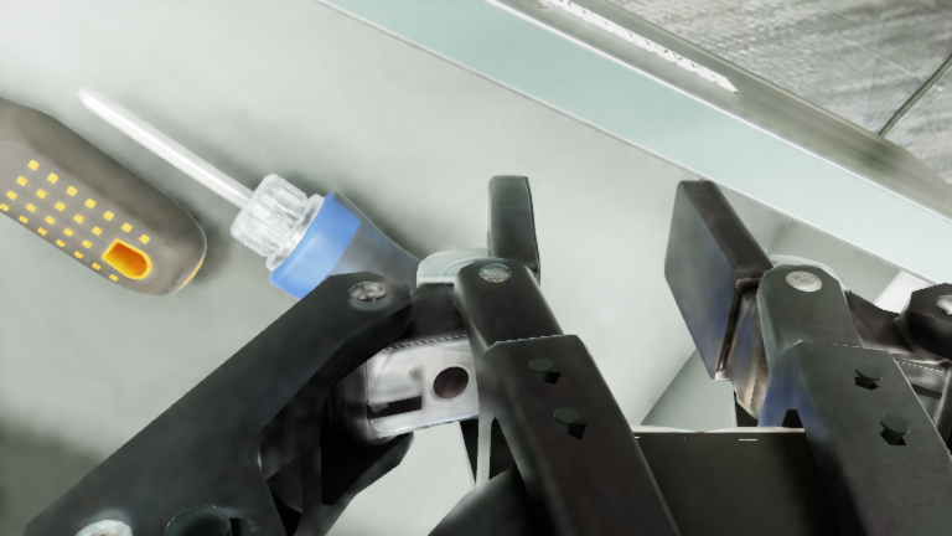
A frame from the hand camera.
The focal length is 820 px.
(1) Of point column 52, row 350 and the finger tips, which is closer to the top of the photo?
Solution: the finger tips
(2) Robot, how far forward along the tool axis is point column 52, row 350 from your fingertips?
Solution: 11.2 cm
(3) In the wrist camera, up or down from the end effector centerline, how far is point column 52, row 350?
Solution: 10.4 cm down
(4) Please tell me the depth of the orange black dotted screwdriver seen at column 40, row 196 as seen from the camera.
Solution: 24.6 cm
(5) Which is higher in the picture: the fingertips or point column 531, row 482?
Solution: the fingertips
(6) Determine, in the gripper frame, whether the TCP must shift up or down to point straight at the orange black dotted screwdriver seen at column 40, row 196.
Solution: down
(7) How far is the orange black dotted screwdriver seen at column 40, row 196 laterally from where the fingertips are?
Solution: 15.4 cm to the left
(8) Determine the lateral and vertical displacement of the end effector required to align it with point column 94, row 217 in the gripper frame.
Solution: 14.0 cm to the left, 3.5 cm down
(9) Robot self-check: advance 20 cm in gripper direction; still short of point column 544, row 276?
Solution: no
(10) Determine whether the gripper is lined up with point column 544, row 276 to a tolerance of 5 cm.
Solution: no
